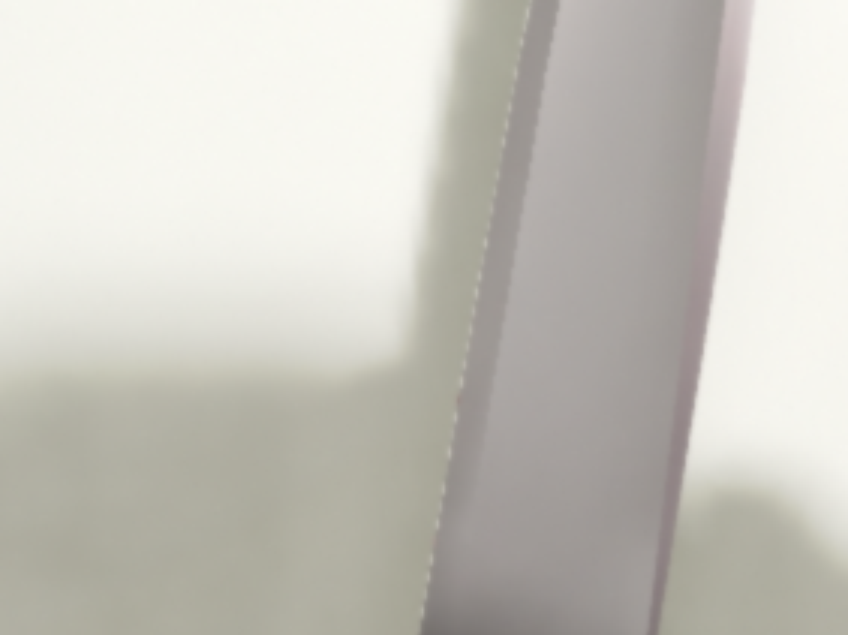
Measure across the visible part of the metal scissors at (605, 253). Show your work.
Actual size ≈ 1.1 cm
Opposite edges: (487, 234), (715, 272)
Size in the image = √((715 − 487)² + (272 − 234)²) = 231 px
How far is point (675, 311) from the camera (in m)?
0.087
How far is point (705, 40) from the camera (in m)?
0.083
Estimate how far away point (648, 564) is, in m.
0.091
